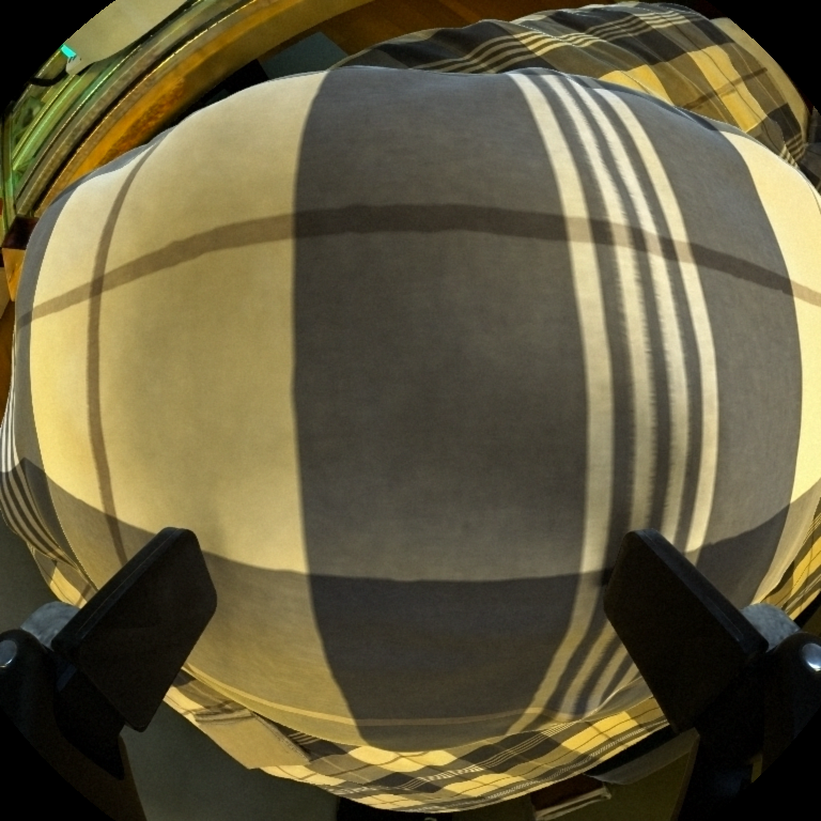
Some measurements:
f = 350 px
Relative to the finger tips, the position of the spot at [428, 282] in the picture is higher.
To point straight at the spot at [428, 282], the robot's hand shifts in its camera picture up.
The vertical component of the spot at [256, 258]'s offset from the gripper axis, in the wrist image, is 6 cm up.
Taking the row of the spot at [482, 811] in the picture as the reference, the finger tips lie above it.
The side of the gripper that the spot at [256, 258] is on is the left.
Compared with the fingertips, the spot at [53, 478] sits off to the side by 16 cm to the left.
